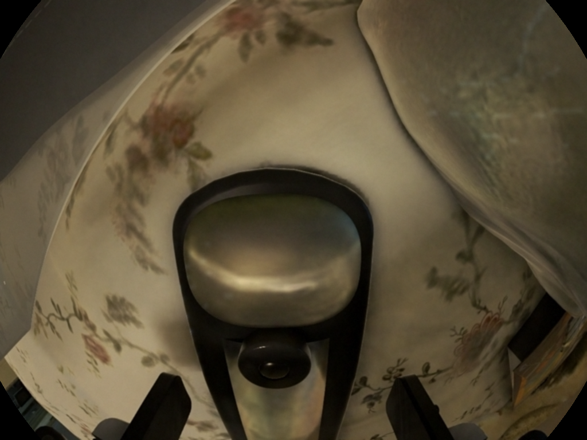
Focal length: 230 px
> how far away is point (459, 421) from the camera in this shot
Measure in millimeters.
about 89 millimeters
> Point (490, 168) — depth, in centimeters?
about 2.7 centimeters
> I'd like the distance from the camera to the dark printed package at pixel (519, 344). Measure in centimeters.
about 7.3 centimeters
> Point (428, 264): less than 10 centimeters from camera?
yep
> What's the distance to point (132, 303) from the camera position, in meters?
about 0.075 meters
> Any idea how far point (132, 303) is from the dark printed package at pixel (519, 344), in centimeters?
about 20.2 centimeters
